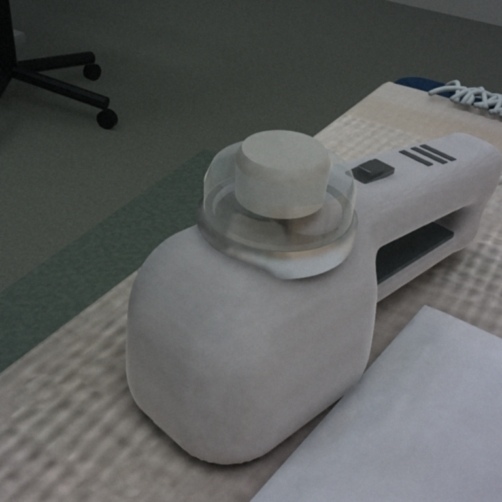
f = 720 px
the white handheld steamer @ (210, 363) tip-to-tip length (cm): 14.8
